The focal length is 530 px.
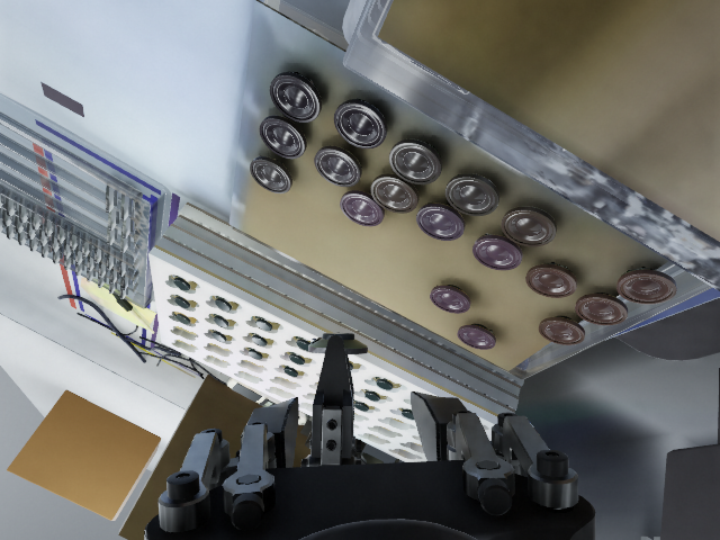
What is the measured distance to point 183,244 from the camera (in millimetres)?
531

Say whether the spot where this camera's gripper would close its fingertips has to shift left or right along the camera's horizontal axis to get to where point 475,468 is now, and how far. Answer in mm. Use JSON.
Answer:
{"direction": "right", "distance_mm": 27}

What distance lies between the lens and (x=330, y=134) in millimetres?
344

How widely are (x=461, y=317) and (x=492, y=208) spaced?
15.4cm

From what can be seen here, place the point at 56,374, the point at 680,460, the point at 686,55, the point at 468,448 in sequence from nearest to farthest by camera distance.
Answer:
1. the point at 468,448
2. the point at 686,55
3. the point at 680,460
4. the point at 56,374

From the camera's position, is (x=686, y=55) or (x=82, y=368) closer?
(x=686, y=55)

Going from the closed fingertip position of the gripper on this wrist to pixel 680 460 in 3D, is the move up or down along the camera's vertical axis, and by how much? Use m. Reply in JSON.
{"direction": "down", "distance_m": 0.228}

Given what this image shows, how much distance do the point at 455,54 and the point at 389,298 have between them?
31.1 centimetres

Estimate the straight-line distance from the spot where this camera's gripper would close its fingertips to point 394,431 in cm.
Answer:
45.7

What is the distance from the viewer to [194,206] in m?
0.549

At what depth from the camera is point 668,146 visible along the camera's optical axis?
0.180m

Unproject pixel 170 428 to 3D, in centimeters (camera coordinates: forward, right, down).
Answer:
(171.4, -60.8, 50.7)

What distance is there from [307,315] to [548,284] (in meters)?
0.249

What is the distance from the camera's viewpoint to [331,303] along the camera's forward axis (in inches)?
21.35

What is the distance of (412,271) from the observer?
0.431m

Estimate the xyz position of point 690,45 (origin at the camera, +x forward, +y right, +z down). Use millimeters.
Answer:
(153, 95, -64)

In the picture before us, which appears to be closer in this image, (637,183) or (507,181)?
(637,183)

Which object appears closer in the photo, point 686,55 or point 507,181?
point 686,55

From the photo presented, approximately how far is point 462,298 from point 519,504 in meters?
0.307

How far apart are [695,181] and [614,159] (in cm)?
2.8

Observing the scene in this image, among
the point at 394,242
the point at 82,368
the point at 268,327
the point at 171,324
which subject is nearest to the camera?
the point at 394,242

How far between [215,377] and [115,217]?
0.511m

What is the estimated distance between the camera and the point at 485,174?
32.1 centimetres

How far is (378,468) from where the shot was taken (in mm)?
133

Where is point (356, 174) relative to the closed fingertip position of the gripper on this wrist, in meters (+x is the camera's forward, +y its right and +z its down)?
(0.122, 0.000, -0.118)

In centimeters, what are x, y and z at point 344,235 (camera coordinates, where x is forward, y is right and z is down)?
(42.8, -1.2, -2.7)

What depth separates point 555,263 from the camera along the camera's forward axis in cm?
35.0
